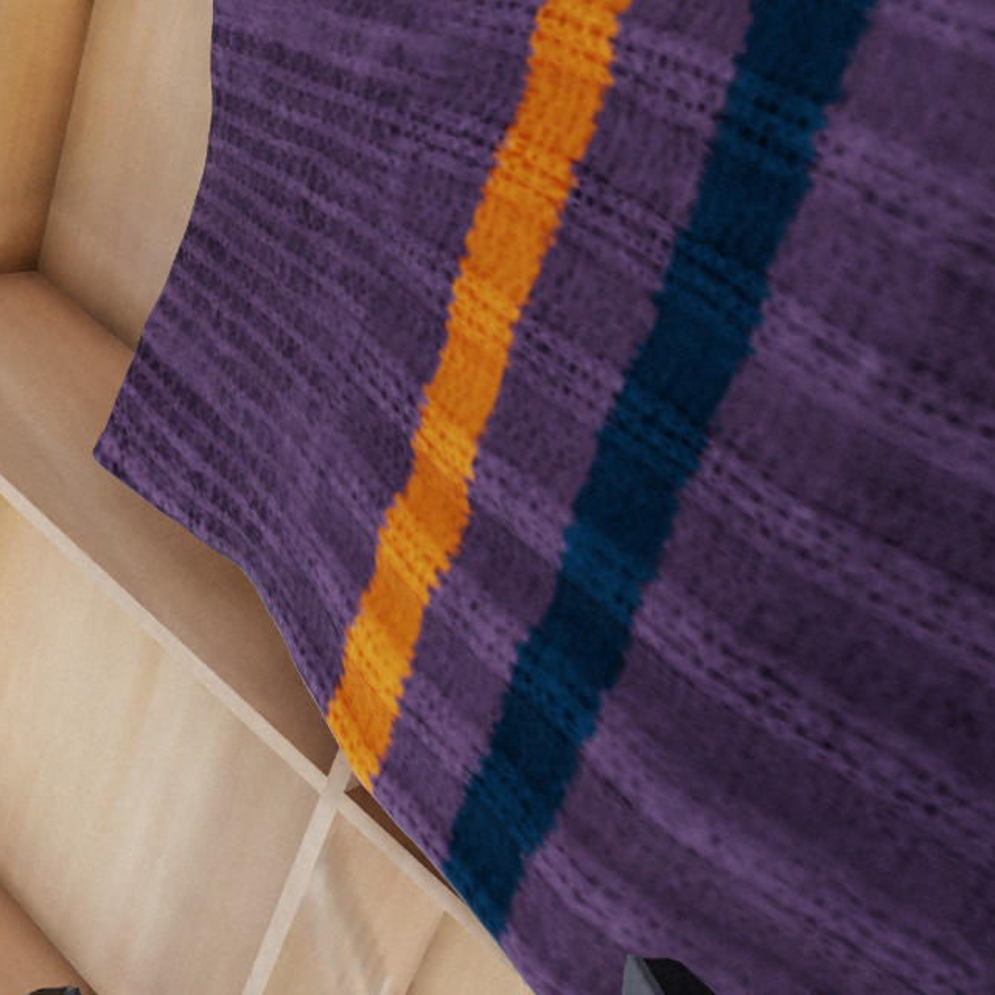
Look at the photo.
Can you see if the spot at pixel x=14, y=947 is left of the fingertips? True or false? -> True
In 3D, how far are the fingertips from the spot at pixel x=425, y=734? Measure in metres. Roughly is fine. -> About 0.04 metres
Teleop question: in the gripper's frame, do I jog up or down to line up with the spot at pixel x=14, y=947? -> Down
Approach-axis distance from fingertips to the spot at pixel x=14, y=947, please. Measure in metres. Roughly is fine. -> About 0.14 metres
